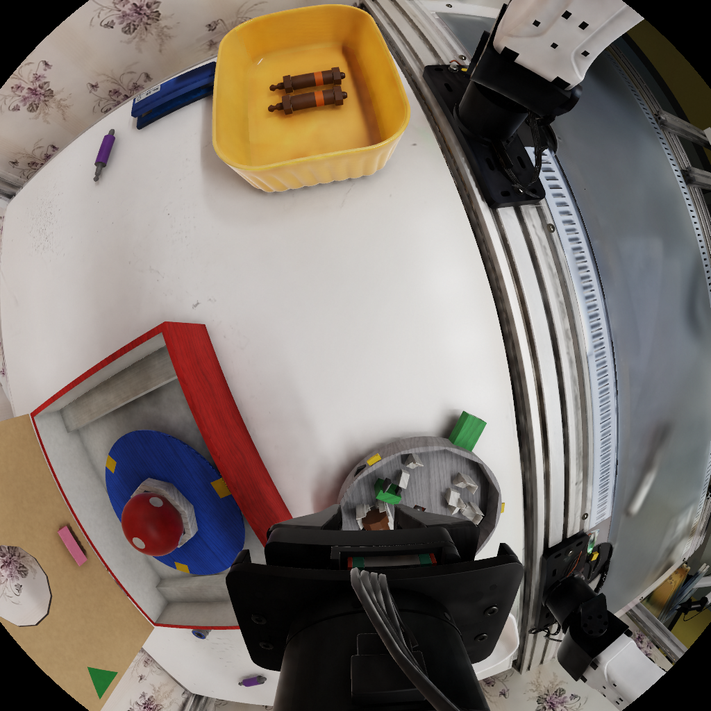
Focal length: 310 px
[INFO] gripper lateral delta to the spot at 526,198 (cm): right: 16.4
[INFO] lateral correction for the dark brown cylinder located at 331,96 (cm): left: 3.2
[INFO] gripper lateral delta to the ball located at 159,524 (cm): left: 17.7
